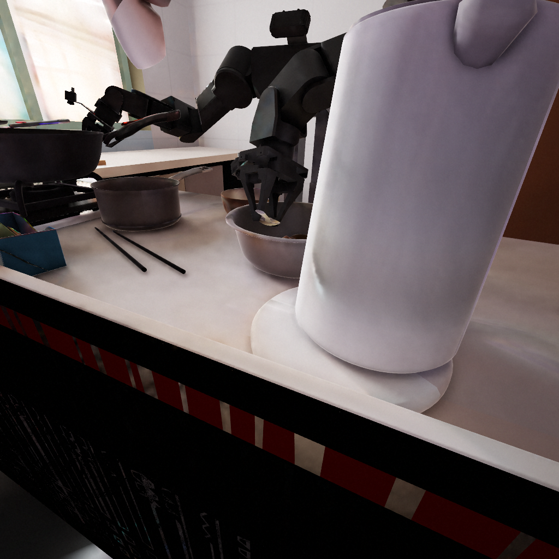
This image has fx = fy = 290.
Please report the distance between the lens and the white electric kettle @ <408, 247>.
Options: 75.9 centimetres | 18.3 centimetres | 154.3 centimetres | 37.3 centimetres
=> 18.3 centimetres
closer to camera: the dark grey saucepan @ <120, 194> or the spot at <80, 182>?
Options: the spot at <80, 182> | the dark grey saucepan @ <120, 194>
=> the dark grey saucepan @ <120, 194>
Measure how much further back the spot at <189, 166> is relative to the spot at <303, 368>.
Options: 304.5 centimetres | 1124.6 centimetres | 585.2 centimetres | 158.4 centimetres
=> 158.4 centimetres
I need to know if the black pan @ <52, 164> is closer than 100 centimetres to the camera.
Options: No | Yes
=> Yes
camera to the spot at <549, 47> distance pls
Options: 7.4 centimetres | 3.8 centimetres | 27.1 centimetres | 14.1 centimetres
=> 14.1 centimetres
How far away from the viewer does the spot at <417, 468> sit?
Options: 17.0 centimetres | 7.6 centimetres | 11.3 centimetres
=> 17.0 centimetres
